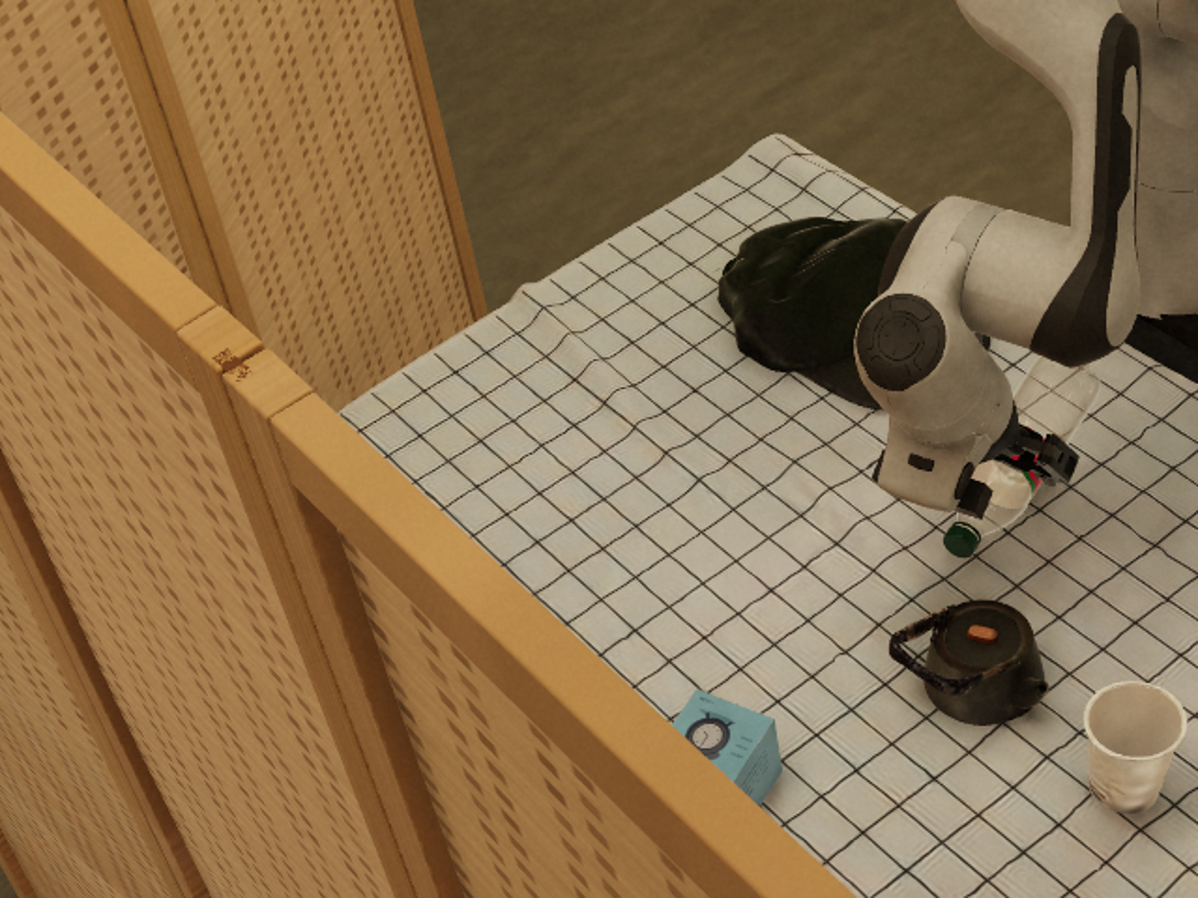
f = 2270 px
need width of the black kettle
(Unit: m) Use a full sentence.
Answer:
The real width of the black kettle is roughly 0.10 meters.
Whats the length of the white cup
(Unit: m) Use a full sentence.
Answer:
The physical length of the white cup comes to roughly 0.10 meters.
What's the actual width across the white cup in m? Use a full sentence.
Answer:
The breadth of the white cup is about 0.07 meters.
What's the actual width across the dark lid in m? Use a full sentence.
Answer:
The dark lid measures 0.06 meters across.
